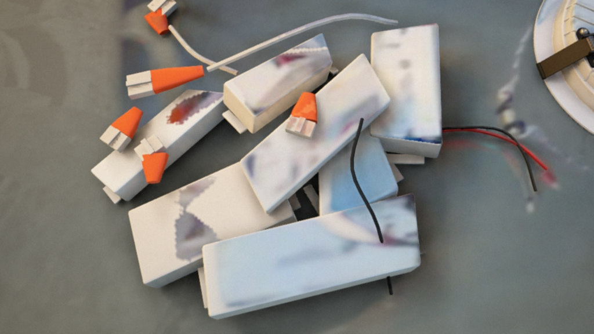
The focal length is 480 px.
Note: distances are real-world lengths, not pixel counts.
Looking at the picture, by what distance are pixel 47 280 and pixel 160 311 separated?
87mm

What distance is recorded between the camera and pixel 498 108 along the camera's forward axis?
341 millimetres

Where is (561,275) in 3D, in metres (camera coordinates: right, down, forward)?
(0.163, 0.067, 0.298)

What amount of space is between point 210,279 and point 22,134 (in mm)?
213

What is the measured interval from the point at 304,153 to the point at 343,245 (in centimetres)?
6.2

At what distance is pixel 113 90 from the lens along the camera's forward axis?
1.268 ft

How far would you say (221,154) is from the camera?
355mm

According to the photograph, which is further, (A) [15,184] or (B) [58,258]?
(A) [15,184]

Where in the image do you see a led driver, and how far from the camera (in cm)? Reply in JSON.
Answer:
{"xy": [415, 101], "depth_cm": 31.9}

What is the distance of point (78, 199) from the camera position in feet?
1.170

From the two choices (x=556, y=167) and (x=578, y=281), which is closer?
(x=578, y=281)

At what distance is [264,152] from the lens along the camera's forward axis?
0.996 ft

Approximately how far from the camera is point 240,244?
293mm

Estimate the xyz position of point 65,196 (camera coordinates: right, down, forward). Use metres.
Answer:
(-0.172, 0.022, 0.359)

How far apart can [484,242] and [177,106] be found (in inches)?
8.96

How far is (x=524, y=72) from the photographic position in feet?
1.143

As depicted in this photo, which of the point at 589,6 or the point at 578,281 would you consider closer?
the point at 578,281

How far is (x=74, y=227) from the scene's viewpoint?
349 millimetres
